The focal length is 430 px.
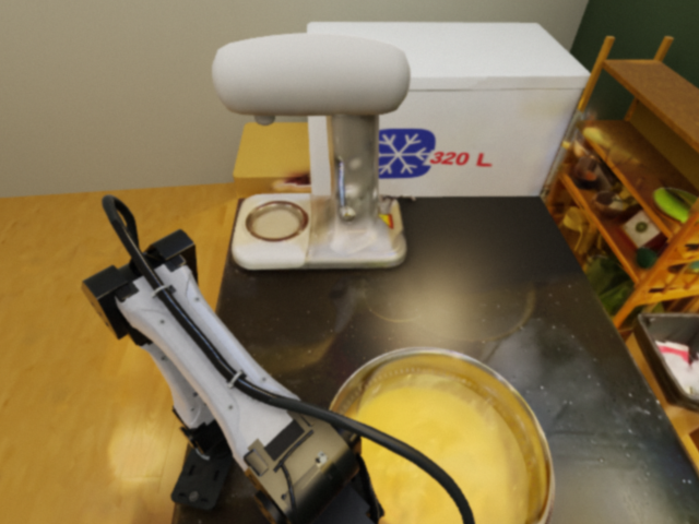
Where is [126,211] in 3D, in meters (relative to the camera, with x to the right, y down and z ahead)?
(-0.232, -0.053, 0.454)

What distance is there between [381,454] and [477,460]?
0.448 ft

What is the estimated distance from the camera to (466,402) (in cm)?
68.4

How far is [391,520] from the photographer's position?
1.894 feet

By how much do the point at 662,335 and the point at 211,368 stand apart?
1.782 meters

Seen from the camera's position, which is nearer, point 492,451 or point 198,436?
point 198,436

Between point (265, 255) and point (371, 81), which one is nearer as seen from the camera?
point (371, 81)

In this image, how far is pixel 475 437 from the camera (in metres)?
0.648

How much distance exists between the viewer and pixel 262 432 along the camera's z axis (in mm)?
343

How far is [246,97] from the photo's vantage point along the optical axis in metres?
0.728

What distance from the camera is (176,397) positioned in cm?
56.9

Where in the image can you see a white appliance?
(286,241)

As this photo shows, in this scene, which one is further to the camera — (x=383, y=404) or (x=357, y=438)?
(x=383, y=404)

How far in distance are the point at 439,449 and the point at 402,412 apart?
0.241 ft

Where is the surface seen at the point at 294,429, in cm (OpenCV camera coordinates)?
(-4.3, 13.1, 34.9)

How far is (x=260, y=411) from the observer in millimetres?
350

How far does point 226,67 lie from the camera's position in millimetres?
707

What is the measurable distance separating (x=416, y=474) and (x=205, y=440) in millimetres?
291
